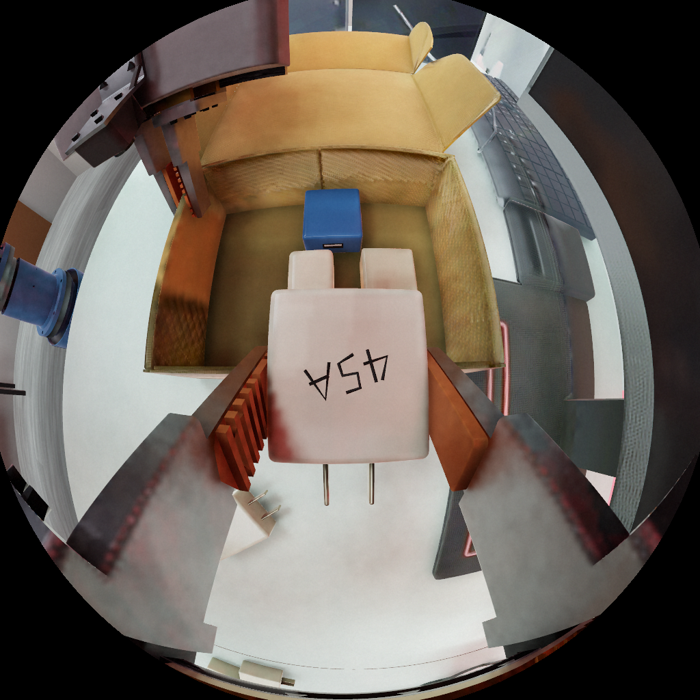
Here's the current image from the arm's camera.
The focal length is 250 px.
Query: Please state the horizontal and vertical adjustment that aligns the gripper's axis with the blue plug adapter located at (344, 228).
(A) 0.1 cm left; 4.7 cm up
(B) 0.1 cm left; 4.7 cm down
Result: (A)
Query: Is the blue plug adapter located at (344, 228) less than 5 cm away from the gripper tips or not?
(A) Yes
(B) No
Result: (B)
